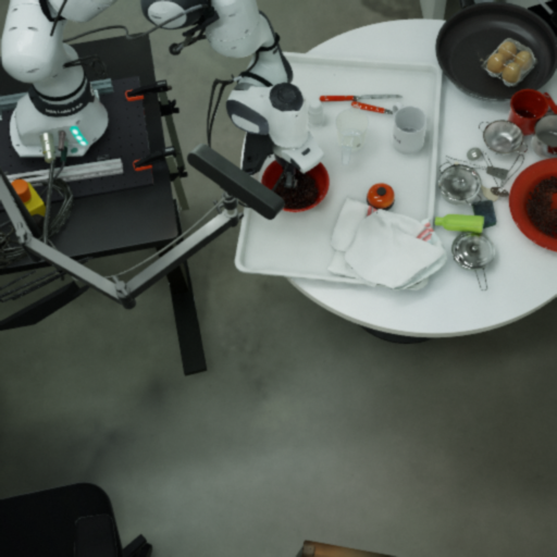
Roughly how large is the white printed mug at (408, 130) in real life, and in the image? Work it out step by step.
Physical span ≈ 11.8 cm
Endpoints: (408, 154), (410, 105)
Apparent span = √((410 − 408)² + (154 − 105)²) = 49 px
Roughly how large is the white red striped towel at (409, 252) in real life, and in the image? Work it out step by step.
Physical span ≈ 21.8 cm
Endpoints: (352, 243), (445, 259)
Apparent span = √((445 − 352)² + (259 − 243)²) = 94 px
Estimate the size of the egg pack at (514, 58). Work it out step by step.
Physical span ≈ 10.4 cm
Endpoints: (497, 78), (525, 46)
Apparent span = √((525 − 497)² + (78 − 46)²) = 43 px
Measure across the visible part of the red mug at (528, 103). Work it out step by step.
Physical span ≈ 9.7 cm
Endpoints: (516, 124), (537, 91)
Apparent span = √((537 − 516)² + (124 − 91)²) = 39 px
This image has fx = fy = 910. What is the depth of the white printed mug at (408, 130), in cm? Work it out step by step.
Distance = focal length × physical span / apparent span = 910 × 11.8 / 49 = 219.1 cm
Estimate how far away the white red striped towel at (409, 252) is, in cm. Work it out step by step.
Distance = focal length × physical span / apparent span = 910 × 21.8 / 94 = 211.0 cm
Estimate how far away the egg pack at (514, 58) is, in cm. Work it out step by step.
Distance = focal length × physical span / apparent span = 910 × 10.4 / 43 = 220.1 cm
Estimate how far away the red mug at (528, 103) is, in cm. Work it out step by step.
Distance = focal length × physical span / apparent span = 910 × 9.7 / 39 = 226.3 cm
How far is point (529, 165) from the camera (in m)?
2.194
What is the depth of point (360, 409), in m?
2.729
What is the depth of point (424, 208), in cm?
217.9
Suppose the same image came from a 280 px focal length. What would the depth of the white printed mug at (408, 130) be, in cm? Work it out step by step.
Distance = focal length × physical span / apparent span = 280 × 11.8 / 49 = 67.4 cm
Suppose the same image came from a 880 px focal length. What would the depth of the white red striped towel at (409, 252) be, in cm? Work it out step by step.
Distance = focal length × physical span / apparent span = 880 × 21.8 / 94 = 204.1 cm
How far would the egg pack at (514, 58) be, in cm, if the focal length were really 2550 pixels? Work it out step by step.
Distance = focal length × physical span / apparent span = 2550 × 10.4 / 43 = 616.7 cm
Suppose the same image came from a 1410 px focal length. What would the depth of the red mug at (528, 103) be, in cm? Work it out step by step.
Distance = focal length × physical span / apparent span = 1410 × 9.7 / 39 = 350.7 cm
